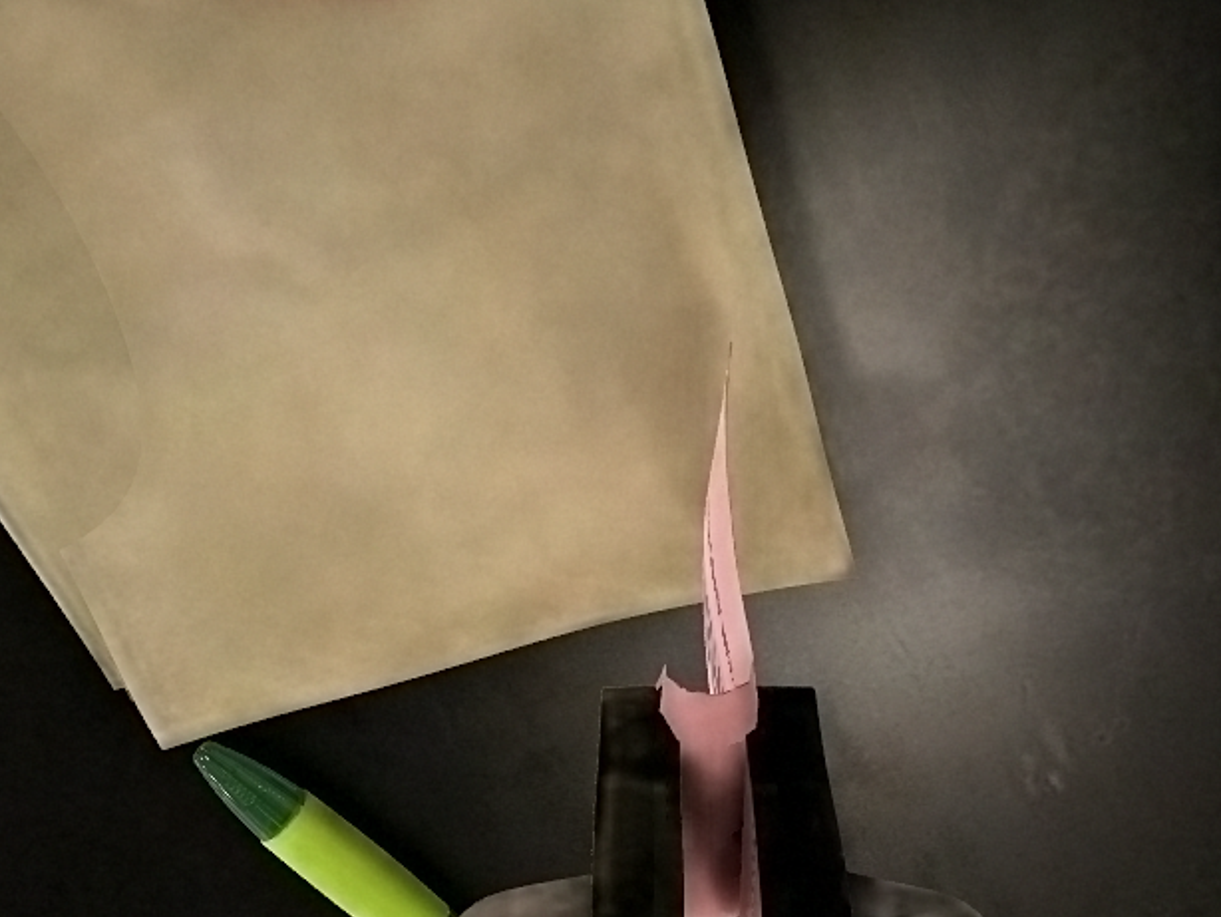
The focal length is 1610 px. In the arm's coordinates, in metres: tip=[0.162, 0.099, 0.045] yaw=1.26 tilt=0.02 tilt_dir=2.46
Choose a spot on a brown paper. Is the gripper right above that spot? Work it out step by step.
Brown paper: pixel (14, 414)
Where the gripper would land: (681, 465)
Gap right in the image ≈ -0.088 m
Gap up in the image ≈ 0.010 m
Image right, in the arm's axes = (cos(yaw), sin(yaw)) = (cos(1.26), sin(1.26)) = (0.306, 0.952)
Image up, in the arm's axes = (-sin(yaw), cos(yaw)) = (-0.952, 0.306)
Move = gap right * image right + gap up * image up = -0.088 * (0.306, 0.952) + 0.010 * (-0.952, 0.306) = (-0.036, -0.081) m
Target = tip + move = (0.162, 0.099) + (-0.036, -0.081) = (0.126, 0.018) m
Distance to move = sqrt((-0.036)^2 + (-0.081)^2) = 0.089 m
Lined up (within 0.02 m)? 0.089 >= 0.02, so no
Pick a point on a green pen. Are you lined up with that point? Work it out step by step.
Green pen: pixel (352, 886)
Where the gripper would land: (681, 465)
Gap right in the image ≈ -0.051 m
Gap up in the image ≈ -0.070 m
Image right, in the arm's axes = (cos(yaw), sin(yaw)) = (cos(1.26), sin(1.26)) = (0.306, 0.952)
Image up, in the arm's axes = (-sin(yaw), cos(yaw)) = (-0.952, 0.306)
Move = gap right * image right + gap up * image up = -0.051 * (0.306, 0.952) + (-0.070) * (-0.952, 0.306) = (0.051, -0.070) m
Target = tip + move = (0.162, 0.099) + (0.051, -0.070) = (0.213, 0.029) m
Distance to move = sqrt(0.051^2 + (-0.070)^2) = 0.087 m
Lined up (within 0.02 m)? 0.087 >= 0.02, so no
